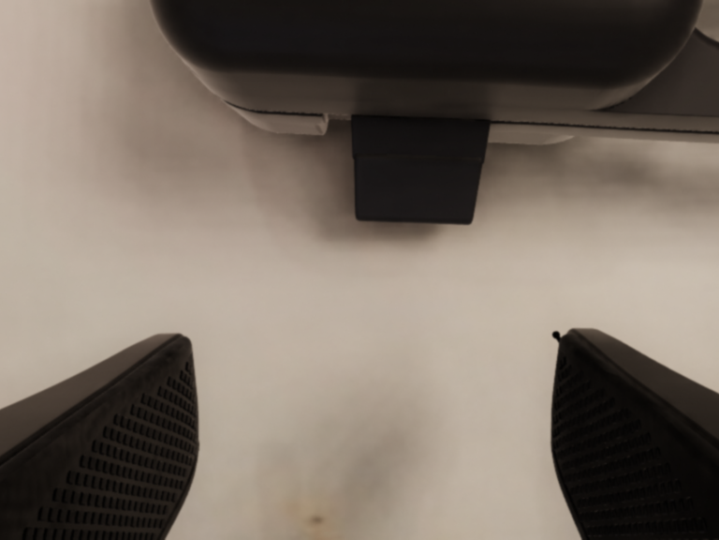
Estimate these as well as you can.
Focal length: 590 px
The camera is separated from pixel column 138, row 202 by 14 centimetres.
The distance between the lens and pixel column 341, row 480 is 14 centimetres.
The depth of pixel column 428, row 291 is 14 centimetres.
